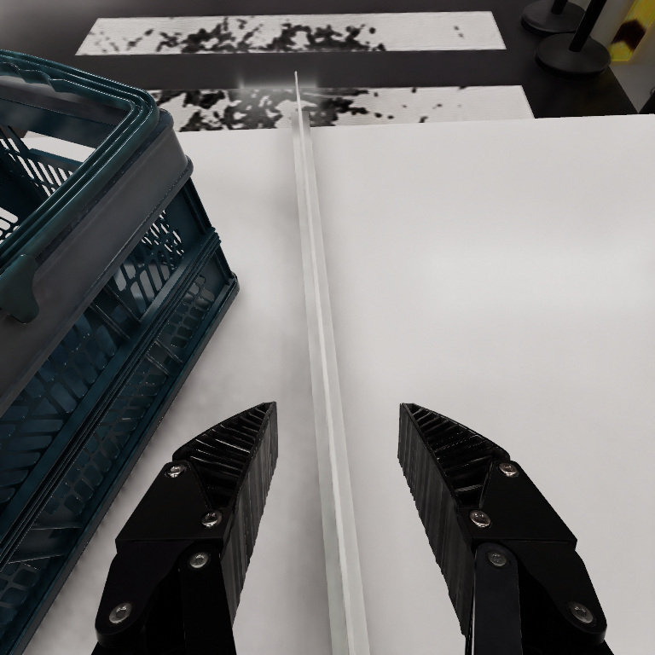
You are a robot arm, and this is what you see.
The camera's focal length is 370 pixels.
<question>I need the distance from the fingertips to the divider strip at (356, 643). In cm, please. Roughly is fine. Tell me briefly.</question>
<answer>About 15 cm from the divider strip at (356, 643).</answer>
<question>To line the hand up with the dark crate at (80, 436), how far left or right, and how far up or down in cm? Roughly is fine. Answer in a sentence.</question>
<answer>Shift it 14 cm to the left and 2 cm down.</answer>
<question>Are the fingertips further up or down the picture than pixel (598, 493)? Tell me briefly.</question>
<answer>In the picture, the fingertips appear further up.</answer>
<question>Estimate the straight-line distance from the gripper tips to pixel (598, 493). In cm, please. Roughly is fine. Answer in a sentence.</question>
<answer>I estimate 21 cm.</answer>
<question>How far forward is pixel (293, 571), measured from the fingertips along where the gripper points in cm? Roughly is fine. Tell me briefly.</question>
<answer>4 cm along the approach axis.</answer>
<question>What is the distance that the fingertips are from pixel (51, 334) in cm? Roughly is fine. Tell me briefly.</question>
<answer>Looks like 13 cm.</answer>
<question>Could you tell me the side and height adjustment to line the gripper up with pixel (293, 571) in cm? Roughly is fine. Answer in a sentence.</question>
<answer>Slide 3 cm to the left and 12 cm down.</answer>
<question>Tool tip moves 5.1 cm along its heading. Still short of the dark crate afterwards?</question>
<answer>No.</answer>
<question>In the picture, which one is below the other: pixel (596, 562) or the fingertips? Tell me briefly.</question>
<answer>Pixel (596, 562) appears below the fingertips in the picture.</answer>
